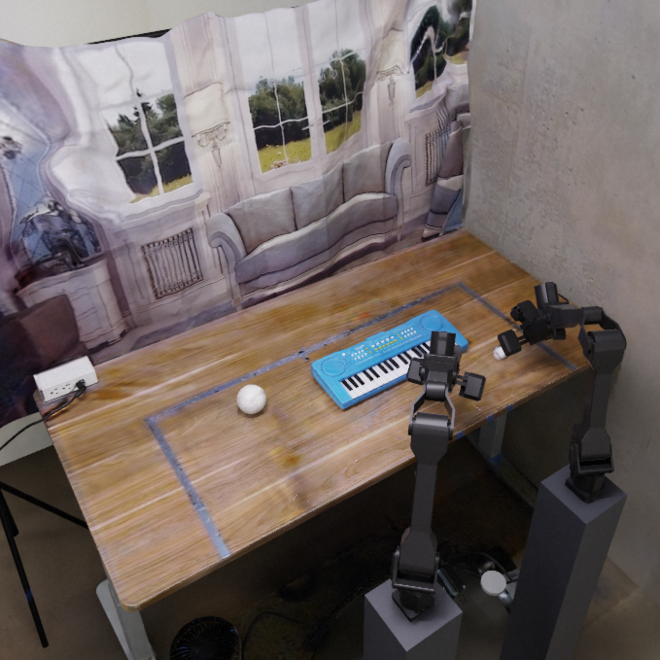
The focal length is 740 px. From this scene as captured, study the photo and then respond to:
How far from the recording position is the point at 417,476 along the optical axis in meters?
1.41

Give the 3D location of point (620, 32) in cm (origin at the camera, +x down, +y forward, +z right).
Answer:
(-73.5, 175.2, 71.8)

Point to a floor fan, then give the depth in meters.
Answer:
[217, 648], 2.280 meters

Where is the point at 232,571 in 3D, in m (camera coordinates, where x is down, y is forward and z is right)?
(0.804, 2.573, -0.323)

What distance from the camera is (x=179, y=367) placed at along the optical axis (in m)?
2.06

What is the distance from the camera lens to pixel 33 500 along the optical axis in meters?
2.39

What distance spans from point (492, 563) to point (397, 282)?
3.310 ft

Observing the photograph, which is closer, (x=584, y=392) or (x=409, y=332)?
(x=409, y=332)

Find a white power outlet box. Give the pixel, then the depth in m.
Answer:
(78, 370), 1.993 m

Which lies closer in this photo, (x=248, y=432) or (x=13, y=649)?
(x=248, y=432)

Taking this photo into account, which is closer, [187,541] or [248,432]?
[187,541]

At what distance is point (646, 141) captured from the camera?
5.915 feet

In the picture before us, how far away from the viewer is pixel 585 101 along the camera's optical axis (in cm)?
192.6

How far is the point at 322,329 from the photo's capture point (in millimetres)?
2179

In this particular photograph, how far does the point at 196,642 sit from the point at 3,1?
76.47 inches

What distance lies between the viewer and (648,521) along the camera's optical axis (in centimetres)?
231.6

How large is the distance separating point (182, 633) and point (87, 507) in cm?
81.2

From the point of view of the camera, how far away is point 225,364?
81.44 inches

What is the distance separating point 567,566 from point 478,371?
0.54 meters
